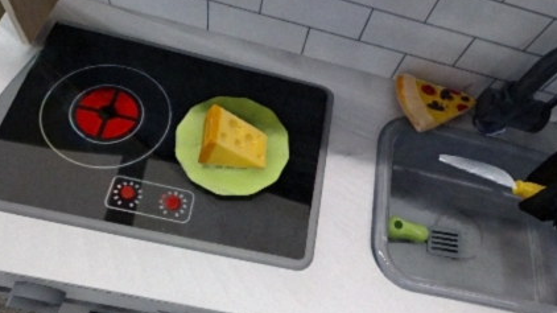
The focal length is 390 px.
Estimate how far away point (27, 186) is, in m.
0.302
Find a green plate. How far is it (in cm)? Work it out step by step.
Location: (186, 140)
Edge pixels: (175, 145), (287, 145)
Apparent size = 287 - 175 = 112 px
Actual size ≈ 9.7 cm
Distance = focal length · actual size / apparent size = 390 · 9.7 / 112 = 33.8 cm
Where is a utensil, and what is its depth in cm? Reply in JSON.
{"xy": [499, 177], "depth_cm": 35.4}
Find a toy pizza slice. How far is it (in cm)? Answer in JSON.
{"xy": [426, 99], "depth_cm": 39.7}
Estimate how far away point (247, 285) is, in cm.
30.9
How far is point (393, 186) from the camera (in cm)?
43.9
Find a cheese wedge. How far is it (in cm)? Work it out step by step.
Location: (236, 143)
Edge pixels: (231, 166), (236, 117)
Apparent size = √((236 - 231)² + (166 - 117)²) = 49 px
Actual size ≈ 4.1 cm
Distance = focal length · actual size / apparent size = 390 · 4.1 / 49 = 32.6 cm
